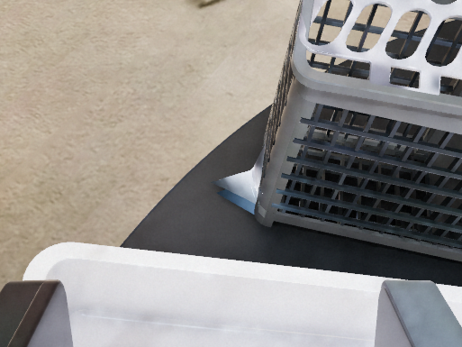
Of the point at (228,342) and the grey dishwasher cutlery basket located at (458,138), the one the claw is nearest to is the point at (228,342).
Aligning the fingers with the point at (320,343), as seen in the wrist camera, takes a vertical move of 129 millimeters down.
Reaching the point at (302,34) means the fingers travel 29 millimeters to the right, 24 millimeters up and 166 millimeters forward.
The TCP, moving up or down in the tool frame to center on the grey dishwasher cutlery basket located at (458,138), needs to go 36 millimeters down.
